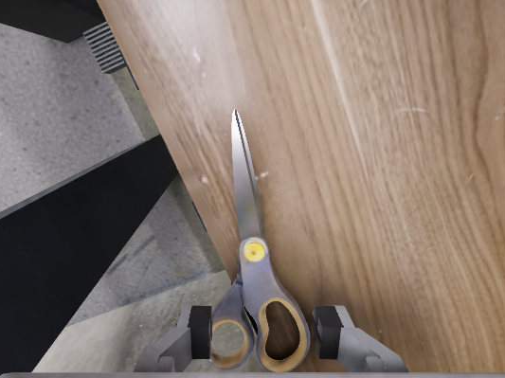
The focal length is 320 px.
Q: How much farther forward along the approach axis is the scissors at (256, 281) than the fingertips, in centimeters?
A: 5.9cm.
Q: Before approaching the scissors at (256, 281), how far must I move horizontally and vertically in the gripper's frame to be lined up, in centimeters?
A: 0.1cm right, 2.0cm down.
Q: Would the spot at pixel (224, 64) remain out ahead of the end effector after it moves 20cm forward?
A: No.
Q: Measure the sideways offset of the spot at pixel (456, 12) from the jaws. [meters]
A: 0.114m right.
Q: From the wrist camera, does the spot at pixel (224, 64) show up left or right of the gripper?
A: Left.
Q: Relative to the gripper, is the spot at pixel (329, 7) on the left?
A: No.
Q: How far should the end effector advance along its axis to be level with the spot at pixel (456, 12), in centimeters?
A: 7.3cm.
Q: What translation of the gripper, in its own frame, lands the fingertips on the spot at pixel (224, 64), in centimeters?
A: 2.0cm left, 12.2cm up, 7.2cm forward.
